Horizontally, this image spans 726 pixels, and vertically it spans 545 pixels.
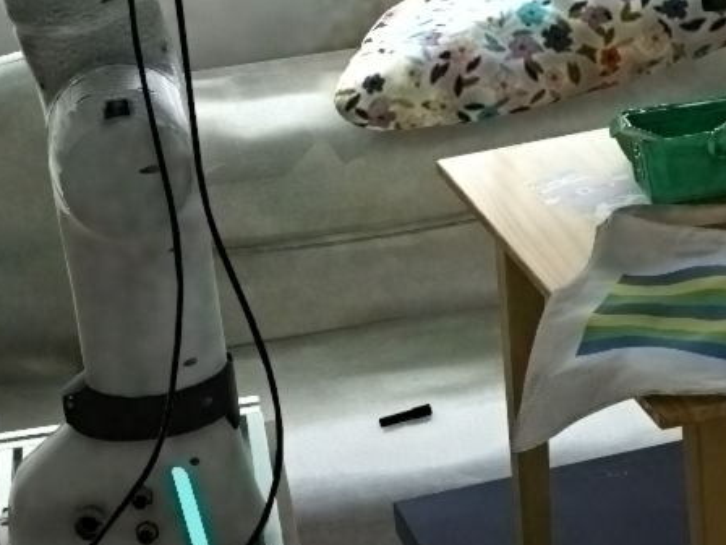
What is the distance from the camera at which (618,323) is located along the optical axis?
209.5 centimetres

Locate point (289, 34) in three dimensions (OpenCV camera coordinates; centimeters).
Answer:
(-10.7, -34.2, 405.4)

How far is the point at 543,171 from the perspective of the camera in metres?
2.448

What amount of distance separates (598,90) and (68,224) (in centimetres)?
175.7

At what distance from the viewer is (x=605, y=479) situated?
10.026ft

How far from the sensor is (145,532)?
2176 mm

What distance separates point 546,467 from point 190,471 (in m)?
0.497

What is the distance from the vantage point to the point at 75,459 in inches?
85.95

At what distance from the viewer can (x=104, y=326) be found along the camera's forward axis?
2.141 meters

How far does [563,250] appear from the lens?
227.0 cm

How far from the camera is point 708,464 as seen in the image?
202.5cm

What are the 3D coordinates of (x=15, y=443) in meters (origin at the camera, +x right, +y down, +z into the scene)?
(-0.301, 0.148, 2.471)

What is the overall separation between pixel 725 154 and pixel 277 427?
0.459 metres
